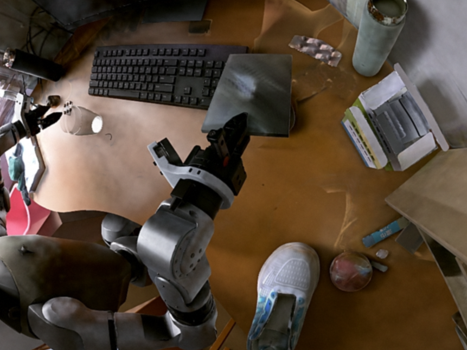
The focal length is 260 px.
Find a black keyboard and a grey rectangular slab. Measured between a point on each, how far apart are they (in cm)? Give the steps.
Black keyboard: pixel (140, 69), depth ≈ 54.6 cm
Grey rectangular slab: pixel (271, 86), depth ≈ 36.7 cm
Gap across the image ≈ 28.8 cm
Depth gap = 54.6 - 36.7 = 17.9 cm
Straight-line distance = √(gap across the image² + depth gap²) = √(28.8² + 17.9²) = 33.9 cm
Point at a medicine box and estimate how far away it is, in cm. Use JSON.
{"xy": [369, 138], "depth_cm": 33.0}
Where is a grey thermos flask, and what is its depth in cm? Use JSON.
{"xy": [386, 17], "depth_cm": 24.8}
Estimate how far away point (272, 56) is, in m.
0.423
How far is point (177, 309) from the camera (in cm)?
25.0
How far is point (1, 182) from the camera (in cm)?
44.8
